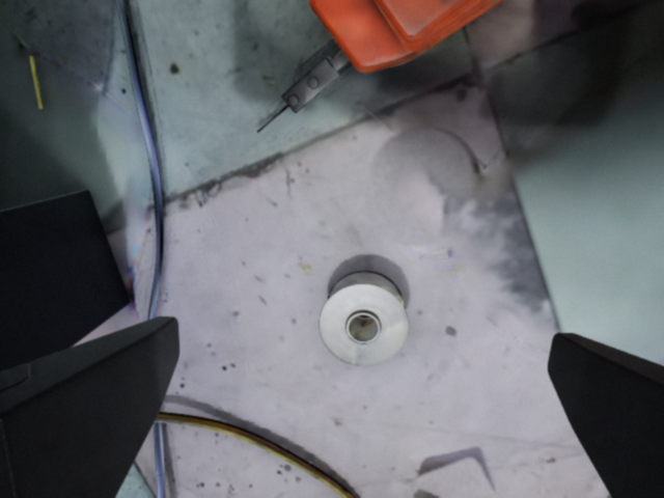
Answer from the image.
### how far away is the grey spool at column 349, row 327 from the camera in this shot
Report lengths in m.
About 0.255 m from the camera.

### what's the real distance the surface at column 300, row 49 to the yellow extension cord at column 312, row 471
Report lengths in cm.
Best guess: 25.9 cm.

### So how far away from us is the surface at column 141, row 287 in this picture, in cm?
The depth is 29.4 cm.

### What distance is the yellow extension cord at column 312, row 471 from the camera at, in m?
Depth: 0.307 m.

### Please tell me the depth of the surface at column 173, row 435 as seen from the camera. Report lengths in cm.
Depth: 32.3 cm.

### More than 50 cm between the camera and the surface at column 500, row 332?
no

